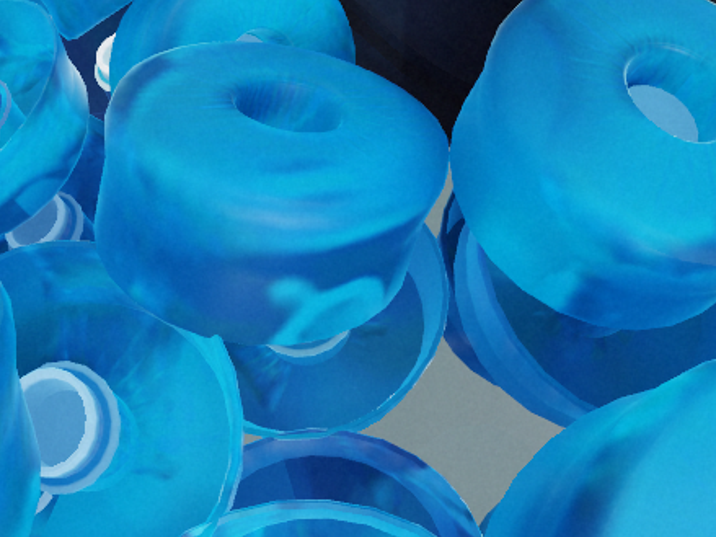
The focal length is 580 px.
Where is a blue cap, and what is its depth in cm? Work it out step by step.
Pixel: (253, 144)
Edges: (101, 177), (430, 211)
Span in the image = √((430 - 101)² + (211 - 177)²) = 331 px
Real span ≈ 4.7 cm
Depth = focal length × real span / span in the image = 580 × 4.7 / 331 = 8.2 cm
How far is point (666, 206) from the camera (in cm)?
6.3
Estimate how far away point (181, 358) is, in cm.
10.1
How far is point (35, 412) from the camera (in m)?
0.086
